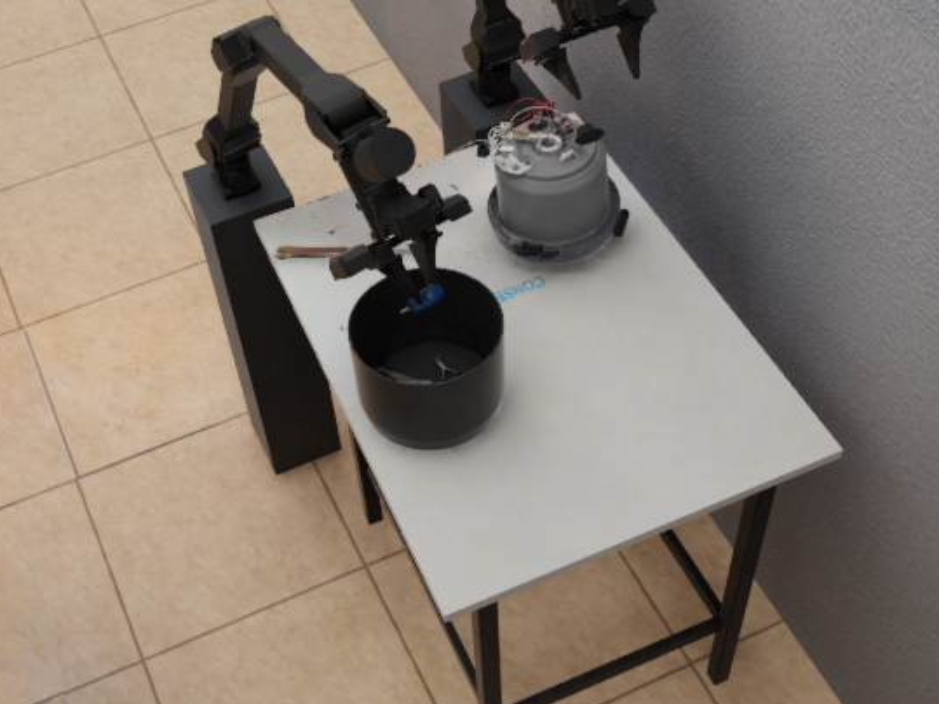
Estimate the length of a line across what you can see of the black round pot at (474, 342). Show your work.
Actual size: about 19.9 cm
Edge pixels: (354, 372), (504, 347)
Size in pixels = sqrt((504 - 354)^2 + (372 - 347)^2) = 152 px
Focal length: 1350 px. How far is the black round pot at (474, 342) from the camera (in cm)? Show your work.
Depth = focal length * actual size / size in pixels = 1350 * 19.9 / 152 = 176.7 cm
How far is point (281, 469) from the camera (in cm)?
264.4
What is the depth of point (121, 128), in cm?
327.7
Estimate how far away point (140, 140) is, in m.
3.248
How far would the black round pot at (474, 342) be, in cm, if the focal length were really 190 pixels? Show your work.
Depth = focal length * actual size / size in pixels = 190 * 19.9 / 152 = 24.9 cm
